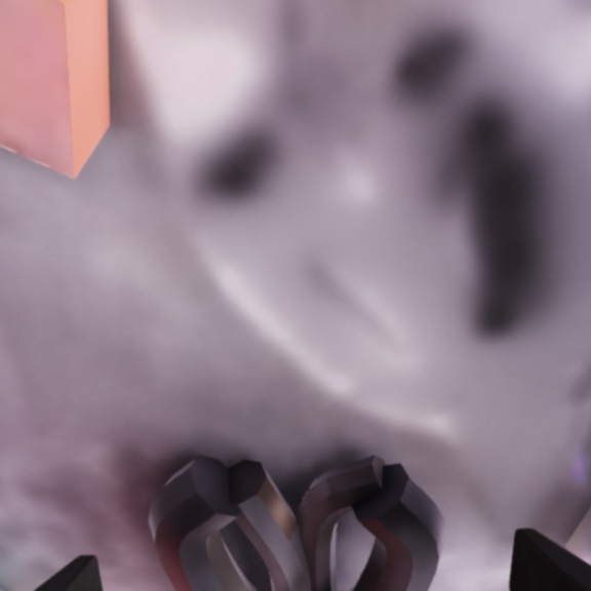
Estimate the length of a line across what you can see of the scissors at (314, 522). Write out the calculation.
Actual size ≈ 5.5 cm
Edge pixels: (149, 522), (445, 522)
Size in the image = 445 - 149 = 296 px
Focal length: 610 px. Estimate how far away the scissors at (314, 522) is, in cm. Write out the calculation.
Depth = focal length * actual size / size in the image = 610 * 5.5 / 296 = 11.3 cm
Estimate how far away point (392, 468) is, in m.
0.117
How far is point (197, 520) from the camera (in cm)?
11.1
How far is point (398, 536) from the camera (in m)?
0.109
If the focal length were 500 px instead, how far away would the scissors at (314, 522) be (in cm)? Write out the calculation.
Depth = focal length * actual size / size in the image = 500 * 5.5 / 296 = 9.3 cm
